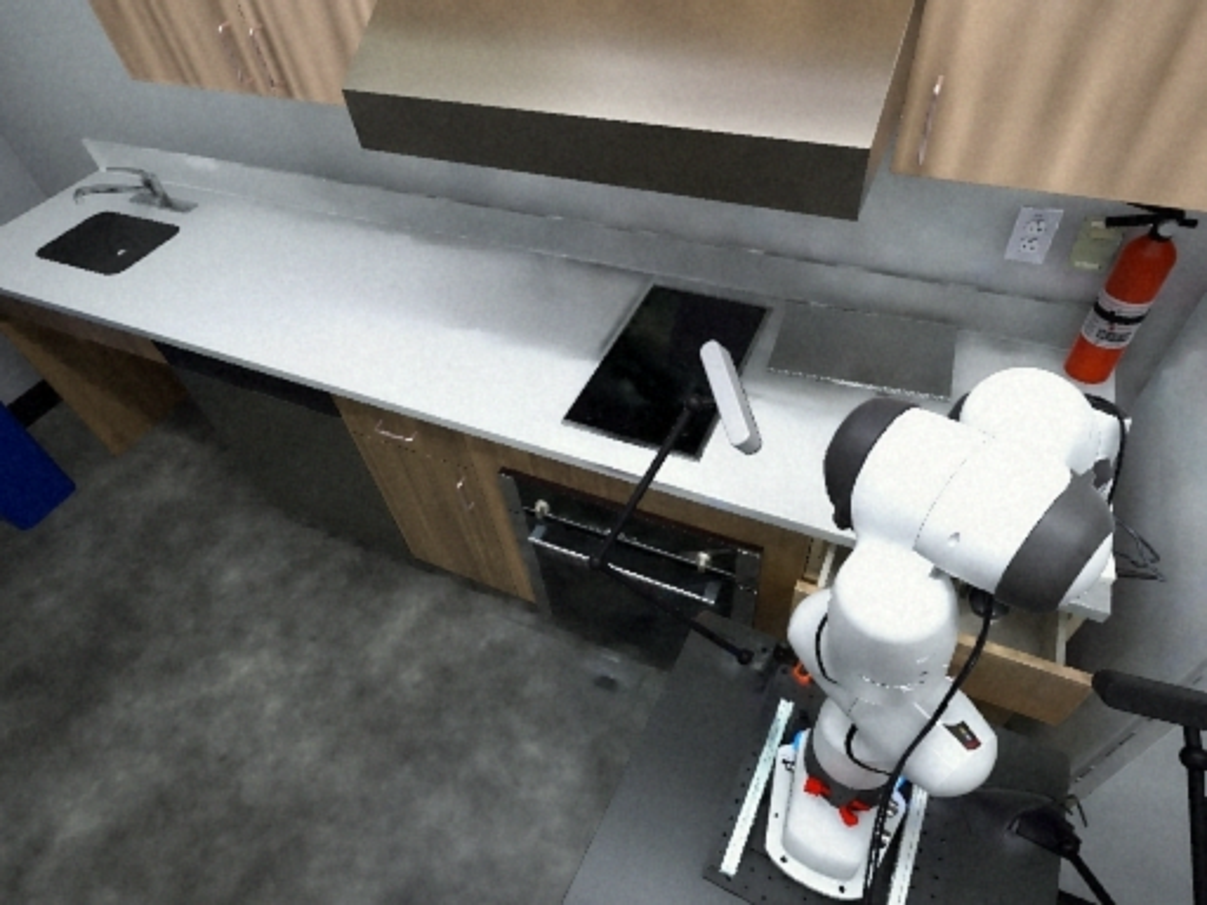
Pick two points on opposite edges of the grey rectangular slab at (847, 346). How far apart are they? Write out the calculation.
Real span ≈ 35.6 cm
Opposite edges: (778, 335), (954, 364)
Span in the image = √((954 − 778)² + (364 − 335)²) = 178 px
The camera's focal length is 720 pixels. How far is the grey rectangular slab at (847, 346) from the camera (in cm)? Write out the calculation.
Depth = focal length × real span / span in the image = 720 × 35.6 / 178 = 144.0 cm
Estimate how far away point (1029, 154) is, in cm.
96.3
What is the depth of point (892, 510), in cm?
57.3
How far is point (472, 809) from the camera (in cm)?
182.6
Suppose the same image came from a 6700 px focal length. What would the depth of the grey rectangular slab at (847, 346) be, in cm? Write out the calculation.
Depth = focal length × real span / span in the image = 6700 × 35.6 / 178 = 1340.0 cm
